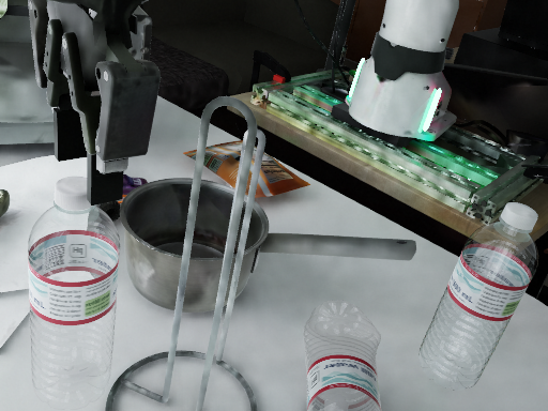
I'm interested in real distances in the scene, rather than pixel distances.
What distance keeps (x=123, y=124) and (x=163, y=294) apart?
0.29m

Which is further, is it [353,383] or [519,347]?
[519,347]

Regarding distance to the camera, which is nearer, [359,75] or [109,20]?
[109,20]

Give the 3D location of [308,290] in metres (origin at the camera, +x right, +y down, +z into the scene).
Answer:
(0.040, 0.098, 0.648)

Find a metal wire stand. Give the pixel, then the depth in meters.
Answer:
(248, 141), 0.343 meters

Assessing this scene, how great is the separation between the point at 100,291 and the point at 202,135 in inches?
5.54

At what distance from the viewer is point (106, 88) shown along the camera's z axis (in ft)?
0.95

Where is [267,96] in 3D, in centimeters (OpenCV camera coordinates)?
(-1.3, -20.5, 106.6)

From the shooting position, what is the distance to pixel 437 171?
2.890 ft

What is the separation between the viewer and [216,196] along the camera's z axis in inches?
25.76

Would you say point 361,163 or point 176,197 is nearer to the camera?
point 176,197

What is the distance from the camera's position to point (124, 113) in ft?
0.98

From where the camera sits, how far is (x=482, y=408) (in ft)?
1.78

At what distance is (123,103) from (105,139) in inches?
0.98

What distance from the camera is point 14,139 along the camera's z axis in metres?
0.76

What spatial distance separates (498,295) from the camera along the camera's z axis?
48.8 centimetres

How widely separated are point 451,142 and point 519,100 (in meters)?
0.14

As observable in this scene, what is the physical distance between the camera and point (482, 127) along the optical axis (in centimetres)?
107.0

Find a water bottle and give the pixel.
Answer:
(486, 290)
